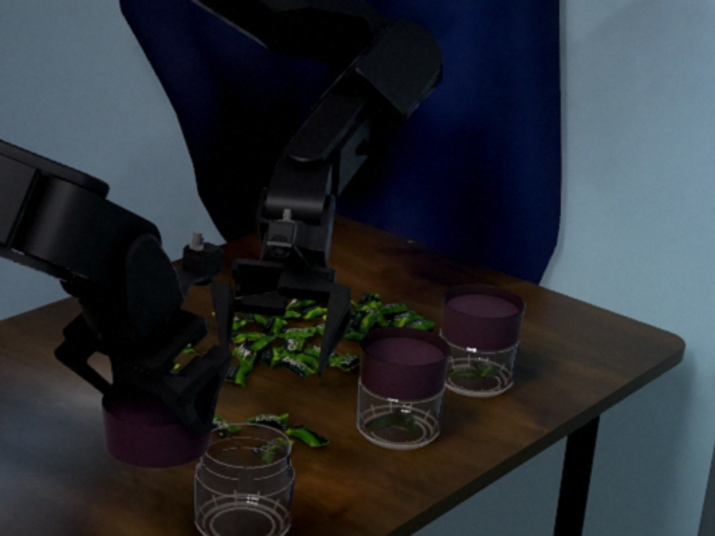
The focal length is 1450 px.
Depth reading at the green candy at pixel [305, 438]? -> 1.49 m
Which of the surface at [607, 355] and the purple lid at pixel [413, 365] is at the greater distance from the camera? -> the surface at [607, 355]
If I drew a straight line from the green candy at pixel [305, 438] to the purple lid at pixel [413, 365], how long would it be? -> 0.14 m
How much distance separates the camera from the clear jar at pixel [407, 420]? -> 1.48 m
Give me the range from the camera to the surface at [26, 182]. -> 1.03 m
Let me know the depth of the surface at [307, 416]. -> 1.56 m
